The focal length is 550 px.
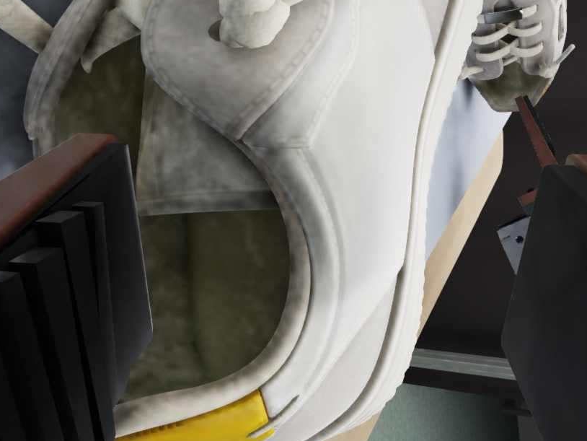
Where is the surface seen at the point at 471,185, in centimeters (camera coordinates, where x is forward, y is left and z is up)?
(48.4, -15.6, 3.0)

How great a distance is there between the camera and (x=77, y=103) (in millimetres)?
101

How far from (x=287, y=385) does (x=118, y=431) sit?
0.074 ft

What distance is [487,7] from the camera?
0.31 metres

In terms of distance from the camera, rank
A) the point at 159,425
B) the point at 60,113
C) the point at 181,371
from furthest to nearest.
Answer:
the point at 181,371 → the point at 60,113 → the point at 159,425

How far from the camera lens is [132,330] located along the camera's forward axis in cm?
6.5

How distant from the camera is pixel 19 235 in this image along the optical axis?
0.04 m

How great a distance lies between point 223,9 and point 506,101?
0.36 metres

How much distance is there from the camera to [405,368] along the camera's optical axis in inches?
4.69

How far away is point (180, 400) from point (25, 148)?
6.1cm

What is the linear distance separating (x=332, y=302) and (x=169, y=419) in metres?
0.03

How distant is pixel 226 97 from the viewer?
7.0 cm

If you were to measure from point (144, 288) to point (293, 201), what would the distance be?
0.02m

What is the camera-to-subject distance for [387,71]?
87 millimetres

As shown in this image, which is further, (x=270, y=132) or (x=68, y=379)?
(x=270, y=132)

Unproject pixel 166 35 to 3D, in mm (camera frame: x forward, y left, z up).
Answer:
(73, 16, 24)

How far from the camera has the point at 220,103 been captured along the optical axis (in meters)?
0.07

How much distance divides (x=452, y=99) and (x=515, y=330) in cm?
31.4

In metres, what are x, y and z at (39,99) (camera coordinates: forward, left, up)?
(0.084, 0.038, 0.018)

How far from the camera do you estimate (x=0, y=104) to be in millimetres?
101

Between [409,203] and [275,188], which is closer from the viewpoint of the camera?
[275,188]

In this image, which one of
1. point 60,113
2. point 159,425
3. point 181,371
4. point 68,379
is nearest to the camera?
point 68,379

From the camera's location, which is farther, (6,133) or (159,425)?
(6,133)
